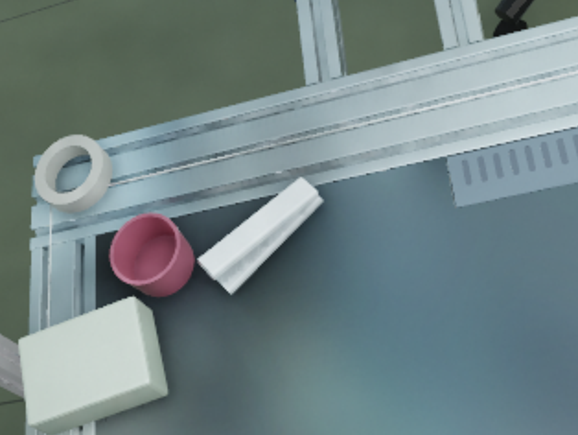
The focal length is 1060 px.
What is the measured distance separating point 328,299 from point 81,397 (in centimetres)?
18.9

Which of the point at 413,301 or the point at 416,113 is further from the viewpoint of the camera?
the point at 416,113

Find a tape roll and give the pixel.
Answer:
(78, 144)

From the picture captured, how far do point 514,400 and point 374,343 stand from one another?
99 millimetres

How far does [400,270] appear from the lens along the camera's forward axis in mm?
760

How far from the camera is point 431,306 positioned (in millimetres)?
742

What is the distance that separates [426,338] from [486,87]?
0.195 meters

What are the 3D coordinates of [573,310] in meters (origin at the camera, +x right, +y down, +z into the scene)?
(0.182, 0.059, 0.712)

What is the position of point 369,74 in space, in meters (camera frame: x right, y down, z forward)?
(0.062, -0.111, 0.832)

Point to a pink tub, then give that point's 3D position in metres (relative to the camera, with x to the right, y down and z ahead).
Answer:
(155,268), at (-0.103, 0.039, 0.817)

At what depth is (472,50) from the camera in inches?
31.97

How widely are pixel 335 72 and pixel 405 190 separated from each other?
0.121 metres

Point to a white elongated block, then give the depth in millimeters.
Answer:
(245, 251), 768 millimeters

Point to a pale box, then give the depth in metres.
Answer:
[59,387], 0.763 metres

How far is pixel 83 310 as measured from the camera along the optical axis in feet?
2.711

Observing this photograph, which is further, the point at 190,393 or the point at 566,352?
the point at 190,393

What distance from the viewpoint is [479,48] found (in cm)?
81.1

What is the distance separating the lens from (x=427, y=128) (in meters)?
0.797

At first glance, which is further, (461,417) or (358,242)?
(358,242)

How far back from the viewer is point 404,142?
80.0 cm

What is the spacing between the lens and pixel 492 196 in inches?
29.93
